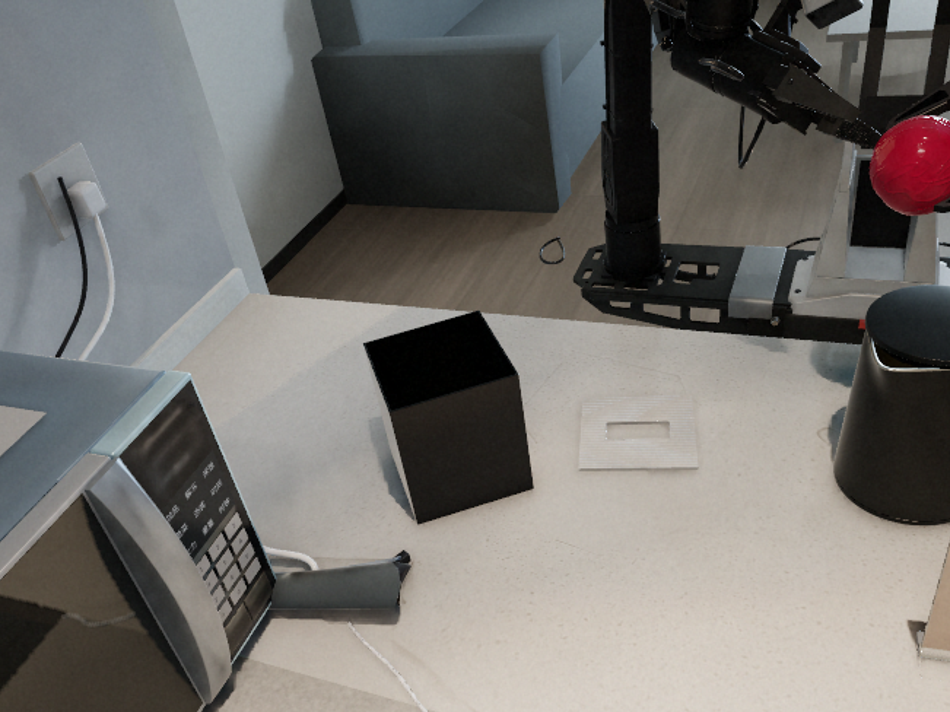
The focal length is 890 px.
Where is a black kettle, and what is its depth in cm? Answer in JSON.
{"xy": [949, 339], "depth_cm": 73.4}
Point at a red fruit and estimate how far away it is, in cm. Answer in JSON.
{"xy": [934, 151], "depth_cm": 71.3}
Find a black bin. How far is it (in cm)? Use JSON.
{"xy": [482, 436], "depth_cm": 88.4}
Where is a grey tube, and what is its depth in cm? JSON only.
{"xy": [292, 587], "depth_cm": 83.4}
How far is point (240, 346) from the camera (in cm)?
126.9
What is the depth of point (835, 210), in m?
1.105
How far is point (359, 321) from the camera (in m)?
1.268
